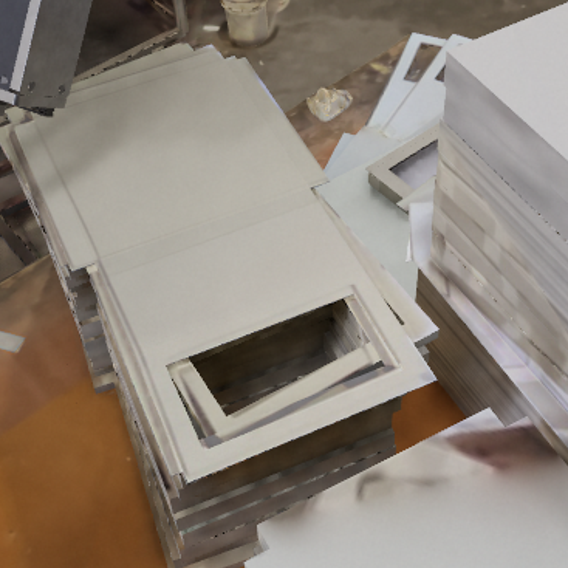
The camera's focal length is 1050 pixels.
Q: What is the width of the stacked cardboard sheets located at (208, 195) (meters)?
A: Just about 0.132m.
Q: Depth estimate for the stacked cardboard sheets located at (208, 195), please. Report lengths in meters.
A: The camera is 0.606m from the stacked cardboard sheets located at (208, 195).
